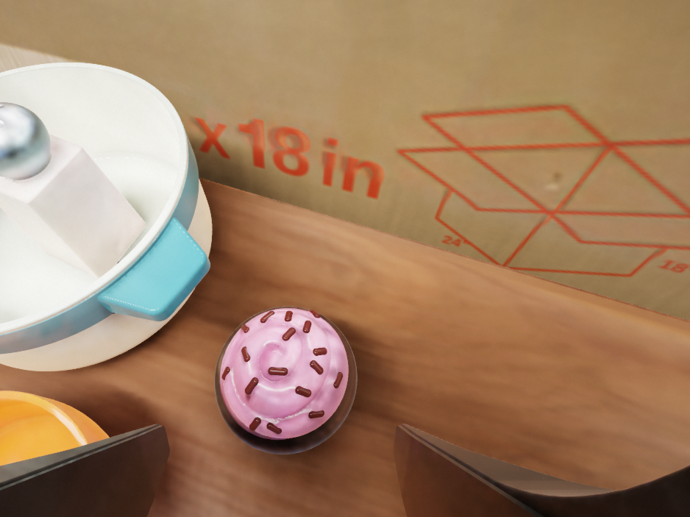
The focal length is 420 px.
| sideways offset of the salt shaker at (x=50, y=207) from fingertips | Left 8.7 centimetres. |
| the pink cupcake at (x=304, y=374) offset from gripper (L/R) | Right 0.7 centimetres. |
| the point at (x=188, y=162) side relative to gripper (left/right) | Left. |
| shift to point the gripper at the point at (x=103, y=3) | Left 9.2 centimetres / up 11.8 centimetres. |
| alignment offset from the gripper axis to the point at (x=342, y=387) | Right 1.9 centimetres / up 0.2 centimetres. |
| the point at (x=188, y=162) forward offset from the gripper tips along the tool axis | 7.0 centimetres. |
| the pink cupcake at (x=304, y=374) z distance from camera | 12.7 centimetres. |
